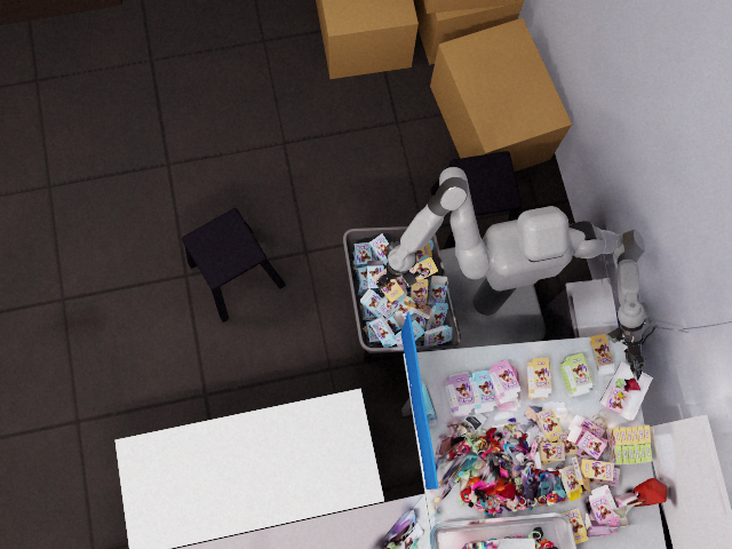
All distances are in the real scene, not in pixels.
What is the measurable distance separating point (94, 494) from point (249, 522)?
109.2 cm

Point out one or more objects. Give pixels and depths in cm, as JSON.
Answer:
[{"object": "flattened purple cartons", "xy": [460, 387], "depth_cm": 311.3}, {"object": "yellow box", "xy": [554, 450], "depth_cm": 306.5}]

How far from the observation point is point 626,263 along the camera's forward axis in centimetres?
306.6

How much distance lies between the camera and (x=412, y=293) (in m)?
3.270

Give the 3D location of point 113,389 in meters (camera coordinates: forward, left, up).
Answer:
(3.855, 1.195, -0.545)

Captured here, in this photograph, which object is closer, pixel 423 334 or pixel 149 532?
pixel 149 532

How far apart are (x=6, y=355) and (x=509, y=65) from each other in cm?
277.3

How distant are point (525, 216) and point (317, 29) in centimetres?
227.9

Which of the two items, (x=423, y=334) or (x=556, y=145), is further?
(x=556, y=145)

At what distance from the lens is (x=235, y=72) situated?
14.115 ft

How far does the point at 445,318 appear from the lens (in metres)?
3.351

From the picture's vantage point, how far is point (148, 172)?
4144mm

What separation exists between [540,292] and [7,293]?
2.613 metres

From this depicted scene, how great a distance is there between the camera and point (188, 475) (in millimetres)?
3046

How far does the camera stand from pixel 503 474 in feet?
9.729

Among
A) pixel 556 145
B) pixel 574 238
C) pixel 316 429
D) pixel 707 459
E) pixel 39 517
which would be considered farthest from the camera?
pixel 556 145

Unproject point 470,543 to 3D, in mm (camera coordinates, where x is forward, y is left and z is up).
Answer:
(2948, -379, -976)

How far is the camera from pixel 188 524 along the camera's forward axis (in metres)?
3.001
